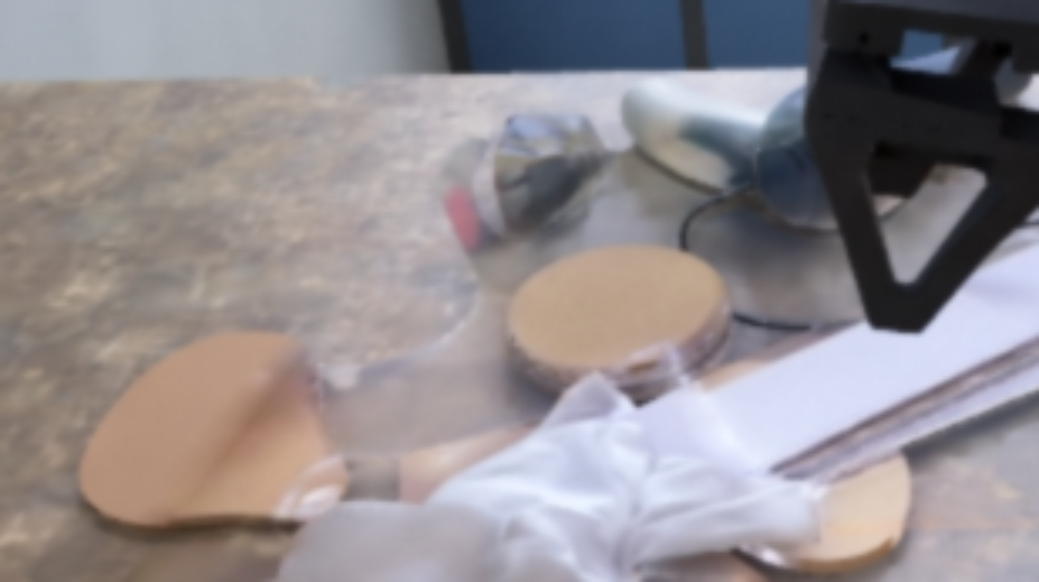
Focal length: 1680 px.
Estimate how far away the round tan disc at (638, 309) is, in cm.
72.8
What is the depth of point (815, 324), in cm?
72.5
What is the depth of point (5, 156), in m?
0.93
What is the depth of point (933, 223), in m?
0.80
